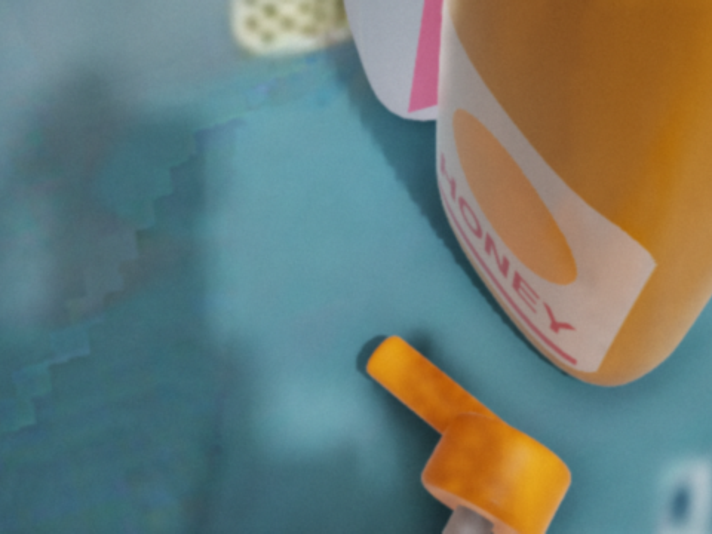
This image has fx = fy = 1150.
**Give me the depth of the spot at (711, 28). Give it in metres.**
0.148 m

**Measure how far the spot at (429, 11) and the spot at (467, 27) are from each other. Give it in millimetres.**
57 mm

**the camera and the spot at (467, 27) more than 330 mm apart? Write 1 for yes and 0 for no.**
0

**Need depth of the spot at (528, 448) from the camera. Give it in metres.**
0.259 m

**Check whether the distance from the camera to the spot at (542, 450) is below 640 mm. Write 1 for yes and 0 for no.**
1

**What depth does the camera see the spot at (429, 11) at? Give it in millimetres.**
265 mm

